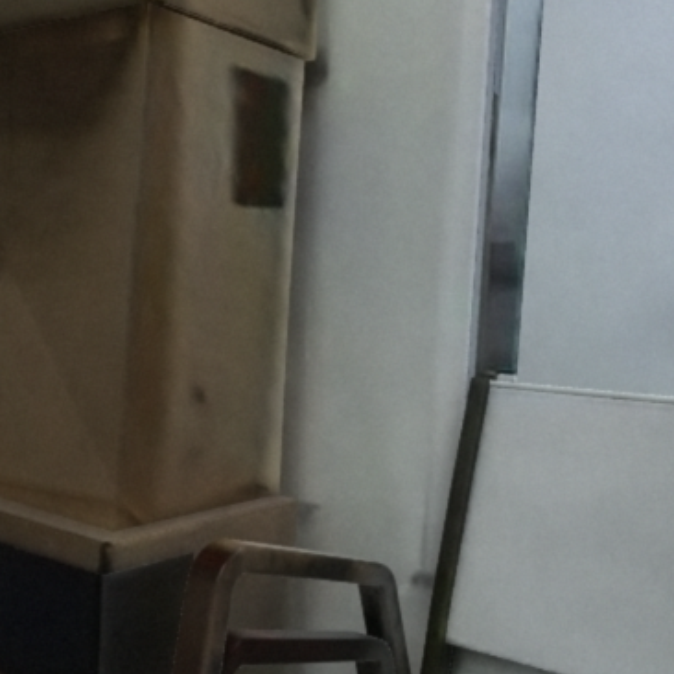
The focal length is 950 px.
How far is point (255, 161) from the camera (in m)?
1.111
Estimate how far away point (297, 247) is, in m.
1.273
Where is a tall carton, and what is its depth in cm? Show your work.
Pixel: (69, 325)
Edges: (58, 515), (87, 14)
Size in the image = sqrt((87 - 58)^2 + (515 - 14)^2) = 502 px
True size: about 54.1 cm
Depth = focal length * true size / size in the image = 950 * 54.1 / 502 = 102.4 cm
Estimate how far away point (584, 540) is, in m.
0.993
